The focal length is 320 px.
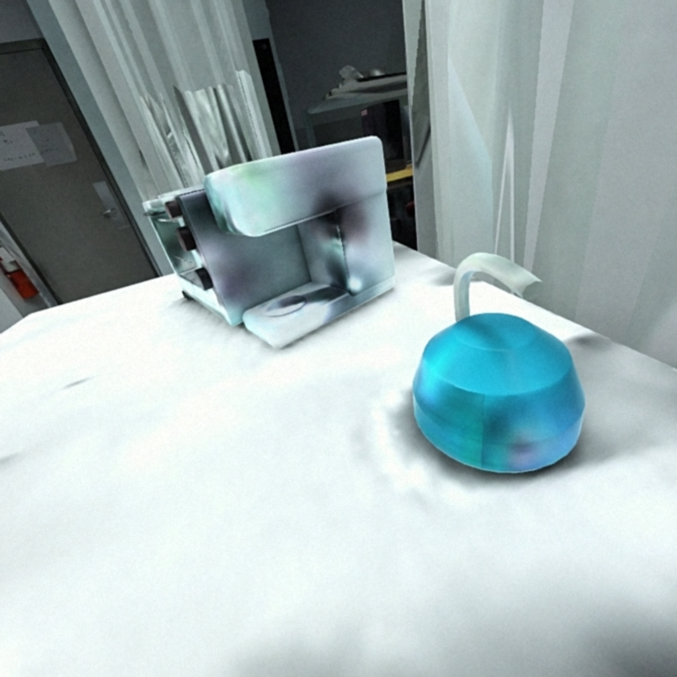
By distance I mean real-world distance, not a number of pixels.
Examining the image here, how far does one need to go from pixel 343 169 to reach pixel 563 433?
348 millimetres

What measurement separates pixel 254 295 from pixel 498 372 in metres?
0.374

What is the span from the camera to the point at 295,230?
49.1 cm

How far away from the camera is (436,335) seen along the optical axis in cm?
24.8

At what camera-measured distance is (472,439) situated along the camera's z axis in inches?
7.92

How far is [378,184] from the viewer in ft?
1.383

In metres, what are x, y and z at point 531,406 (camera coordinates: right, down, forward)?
(0.113, 0.040, 0.187)

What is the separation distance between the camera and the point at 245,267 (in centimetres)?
46.0

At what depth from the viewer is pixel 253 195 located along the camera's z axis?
329 millimetres

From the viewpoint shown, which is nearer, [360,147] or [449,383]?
[449,383]

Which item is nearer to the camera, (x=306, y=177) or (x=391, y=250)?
(x=306, y=177)

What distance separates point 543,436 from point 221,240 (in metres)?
0.415

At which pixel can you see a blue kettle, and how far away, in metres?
[494,407], 0.191 metres

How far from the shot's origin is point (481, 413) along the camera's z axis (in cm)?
19.5

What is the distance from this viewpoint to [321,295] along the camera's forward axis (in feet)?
1.510

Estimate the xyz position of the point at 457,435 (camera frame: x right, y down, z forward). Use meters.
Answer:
(0.077, 0.063, 0.208)

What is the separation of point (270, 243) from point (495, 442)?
39.7 cm

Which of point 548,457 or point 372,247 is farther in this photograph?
point 372,247
